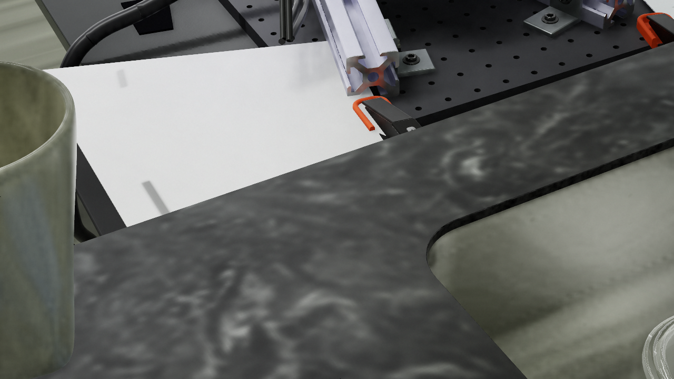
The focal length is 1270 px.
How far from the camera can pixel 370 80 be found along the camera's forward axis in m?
0.949

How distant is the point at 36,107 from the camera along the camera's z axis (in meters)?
0.508

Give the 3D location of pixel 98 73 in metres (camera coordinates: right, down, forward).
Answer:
(-0.185, -0.090, 0.987)

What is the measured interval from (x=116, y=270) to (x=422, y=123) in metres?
0.348

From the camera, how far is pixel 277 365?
1.963 ft

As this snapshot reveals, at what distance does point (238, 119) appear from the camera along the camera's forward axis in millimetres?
931

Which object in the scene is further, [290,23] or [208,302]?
[290,23]

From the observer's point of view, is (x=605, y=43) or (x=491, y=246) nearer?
(x=491, y=246)

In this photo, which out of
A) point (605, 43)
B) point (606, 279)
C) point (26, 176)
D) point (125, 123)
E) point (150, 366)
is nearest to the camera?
point (26, 176)

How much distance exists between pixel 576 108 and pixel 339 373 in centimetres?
25.6

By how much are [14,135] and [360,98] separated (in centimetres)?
45.6

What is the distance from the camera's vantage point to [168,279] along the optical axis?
649 millimetres

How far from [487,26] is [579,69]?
0.303 ft

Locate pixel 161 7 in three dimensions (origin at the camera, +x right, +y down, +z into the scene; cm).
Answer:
(-14.2, -14.8, 103.1)

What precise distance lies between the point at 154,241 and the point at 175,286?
3.8 centimetres

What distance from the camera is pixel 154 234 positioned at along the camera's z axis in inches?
26.67

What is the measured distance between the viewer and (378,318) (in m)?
0.621

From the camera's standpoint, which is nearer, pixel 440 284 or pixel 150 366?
pixel 150 366

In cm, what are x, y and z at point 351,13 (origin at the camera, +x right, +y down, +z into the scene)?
(1.1, -13.9, 100.4)

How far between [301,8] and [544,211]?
0.422 m

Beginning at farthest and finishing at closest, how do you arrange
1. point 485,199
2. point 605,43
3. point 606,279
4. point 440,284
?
1. point 605,43
2. point 606,279
3. point 485,199
4. point 440,284

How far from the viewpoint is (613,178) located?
0.723 meters

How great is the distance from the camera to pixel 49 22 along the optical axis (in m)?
1.121
